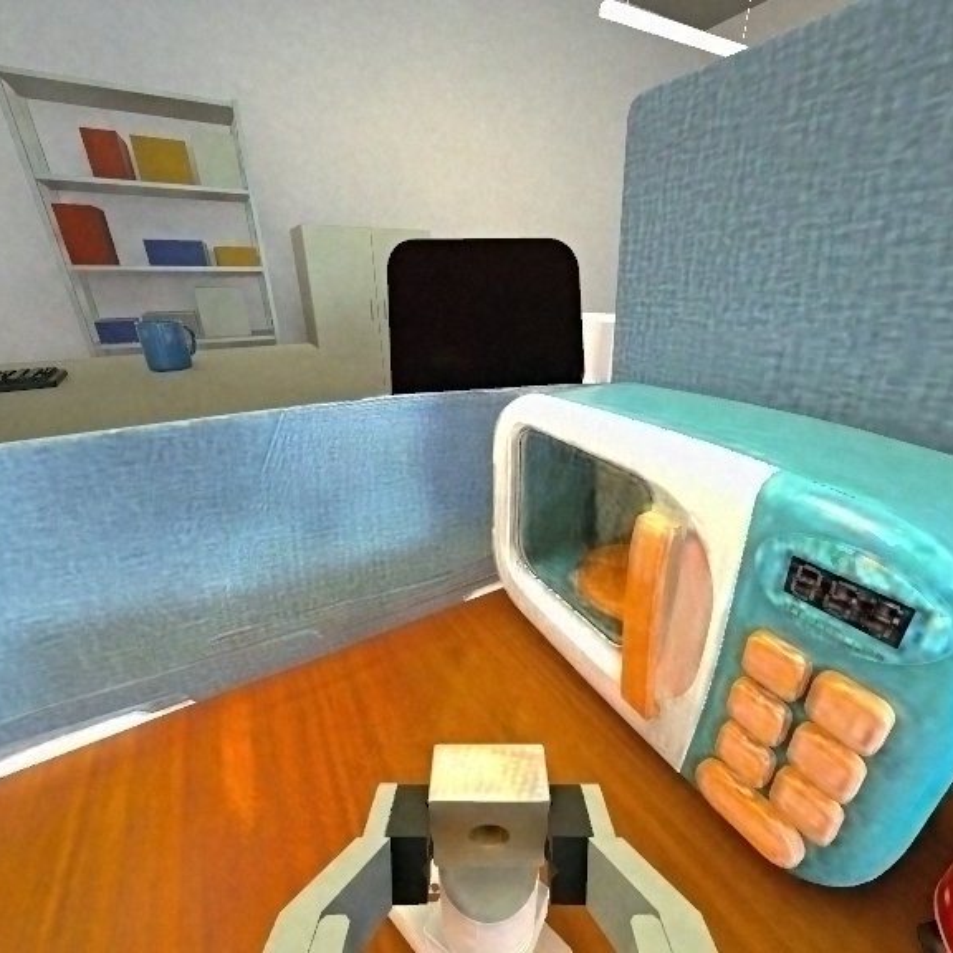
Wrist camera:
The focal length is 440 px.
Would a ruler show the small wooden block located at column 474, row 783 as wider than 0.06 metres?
no
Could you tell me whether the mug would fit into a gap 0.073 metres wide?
no
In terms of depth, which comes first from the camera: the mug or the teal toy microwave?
the teal toy microwave
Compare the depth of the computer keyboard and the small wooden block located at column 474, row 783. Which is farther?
the computer keyboard
